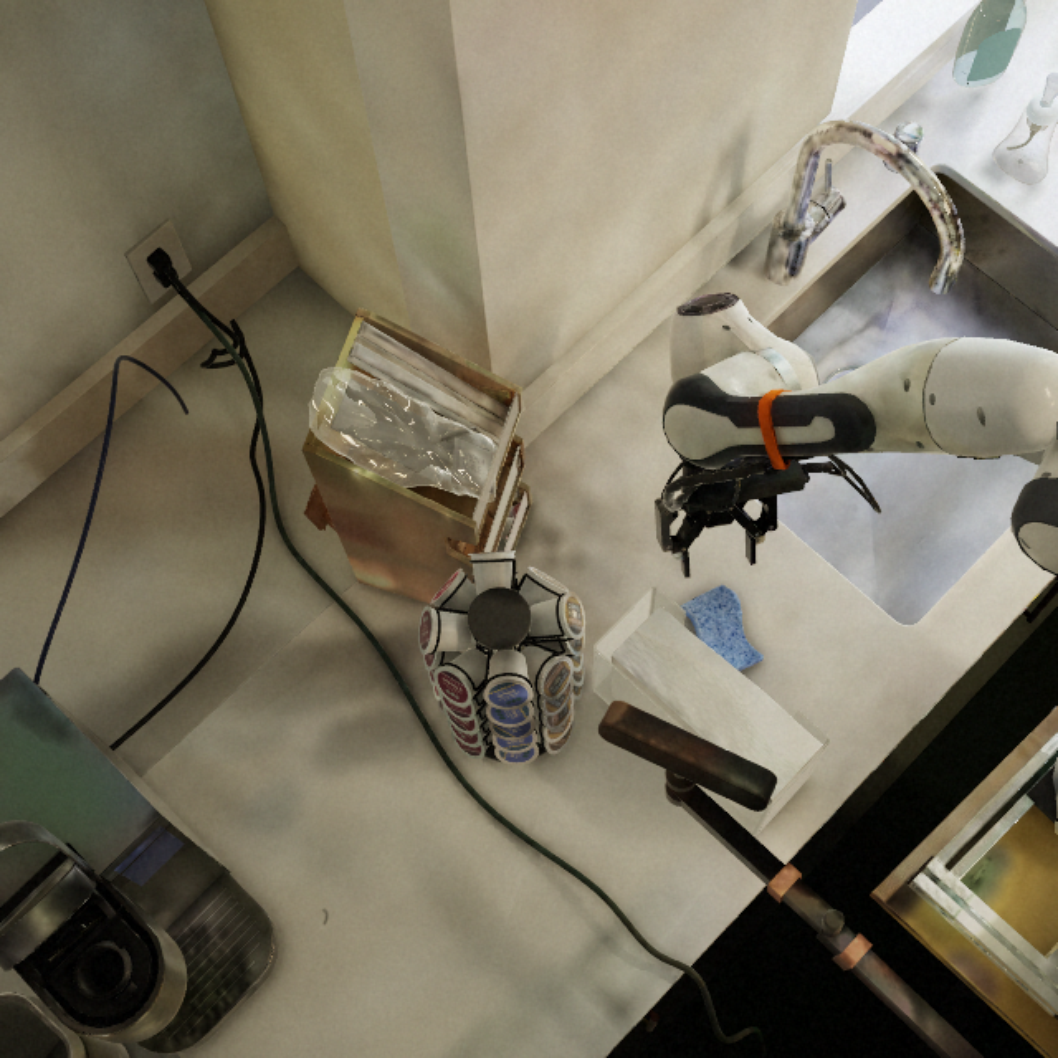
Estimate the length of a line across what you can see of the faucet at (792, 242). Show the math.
Actual span ≈ 5.8 cm
Opposite edges: (770, 230), (808, 250)
Span in the image = sqrt((808 - 770)^2 + (250 - 230)^2) = 43 px
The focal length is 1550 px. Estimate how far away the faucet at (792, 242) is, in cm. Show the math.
Depth = focal length * actual span / span in the image = 1550 * 5.8 / 43 = 209.1 cm
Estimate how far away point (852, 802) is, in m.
2.699
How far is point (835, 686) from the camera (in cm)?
188.7
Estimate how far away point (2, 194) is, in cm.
163.5
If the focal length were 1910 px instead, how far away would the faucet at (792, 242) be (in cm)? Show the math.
Depth = focal length * actual span / span in the image = 1910 * 5.8 / 43 = 257.6 cm
